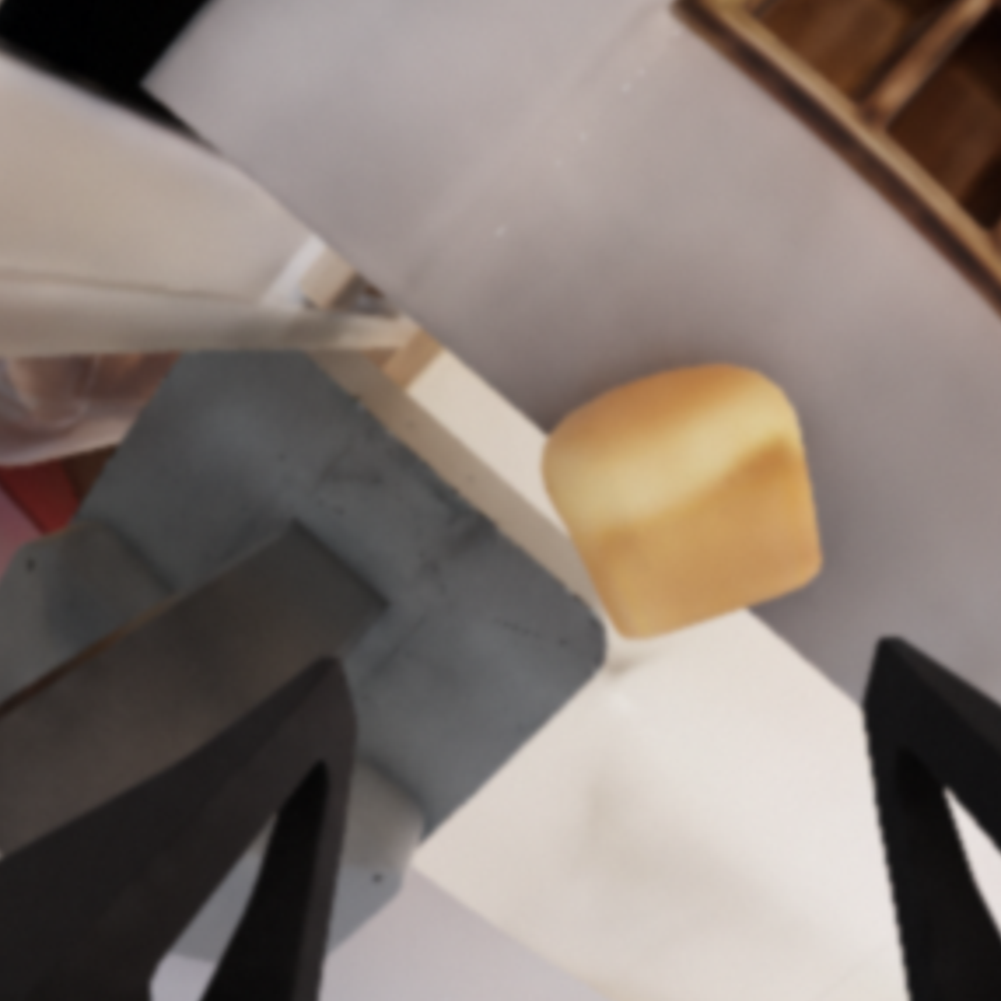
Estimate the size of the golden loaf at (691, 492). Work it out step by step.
Actual size: about 5.2 cm
Edges: (570, 537), (804, 452)
Size in pixels = sqrt((804 - 570)^2 + (537 - 452)^2) = 249 px
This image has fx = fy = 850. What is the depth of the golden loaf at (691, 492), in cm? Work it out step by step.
Depth = focal length * actual size / size in pixels = 850 * 5.2 / 249 = 17.8 cm
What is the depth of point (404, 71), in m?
0.20
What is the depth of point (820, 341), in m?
0.21
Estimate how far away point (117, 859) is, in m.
0.06
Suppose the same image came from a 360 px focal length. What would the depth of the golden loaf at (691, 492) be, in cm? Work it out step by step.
Depth = focal length * actual size / size in pixels = 360 * 5.2 / 249 = 7.5 cm
